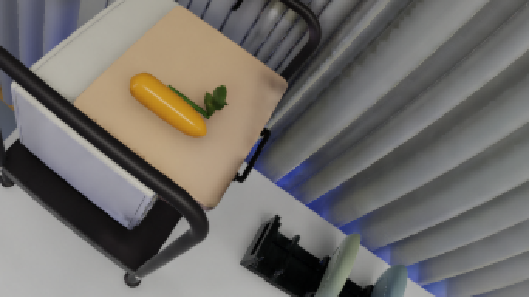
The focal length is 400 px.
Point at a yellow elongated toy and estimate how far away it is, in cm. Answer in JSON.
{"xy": [146, 90], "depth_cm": 51.3}
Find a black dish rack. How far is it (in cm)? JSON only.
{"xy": [293, 269], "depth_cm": 84.2}
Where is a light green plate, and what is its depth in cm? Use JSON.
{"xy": [322, 296], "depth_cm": 70.1}
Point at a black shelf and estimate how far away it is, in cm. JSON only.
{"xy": [126, 251], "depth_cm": 65.1}
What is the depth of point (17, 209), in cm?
71.1
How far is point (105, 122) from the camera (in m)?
0.509
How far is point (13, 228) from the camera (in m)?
0.689
